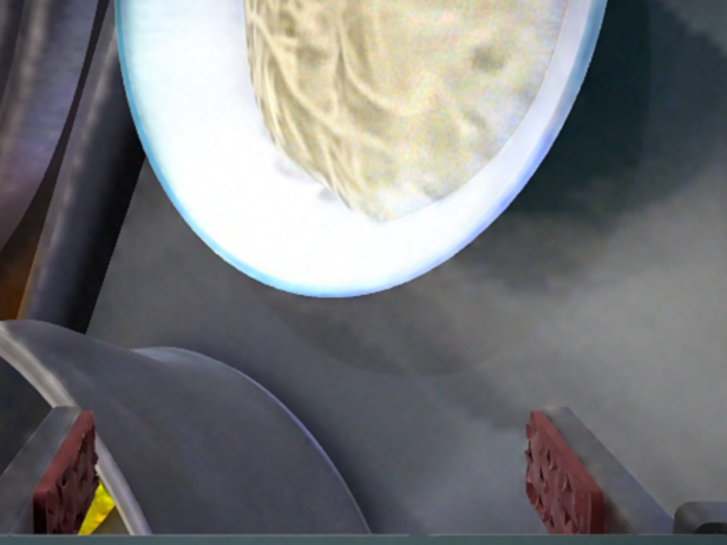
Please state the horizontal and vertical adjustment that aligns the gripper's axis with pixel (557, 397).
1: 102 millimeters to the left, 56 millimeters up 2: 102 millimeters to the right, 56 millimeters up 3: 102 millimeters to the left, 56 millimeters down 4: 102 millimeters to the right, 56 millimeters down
4
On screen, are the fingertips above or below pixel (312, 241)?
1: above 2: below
2
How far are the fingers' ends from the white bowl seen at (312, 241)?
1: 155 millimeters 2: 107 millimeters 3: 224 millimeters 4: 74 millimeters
3
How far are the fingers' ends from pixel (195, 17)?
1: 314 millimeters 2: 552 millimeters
1
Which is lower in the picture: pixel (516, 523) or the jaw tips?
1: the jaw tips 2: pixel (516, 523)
2
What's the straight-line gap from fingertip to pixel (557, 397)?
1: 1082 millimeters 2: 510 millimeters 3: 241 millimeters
3
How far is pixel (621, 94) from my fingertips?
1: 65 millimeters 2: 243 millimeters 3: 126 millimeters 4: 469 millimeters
2
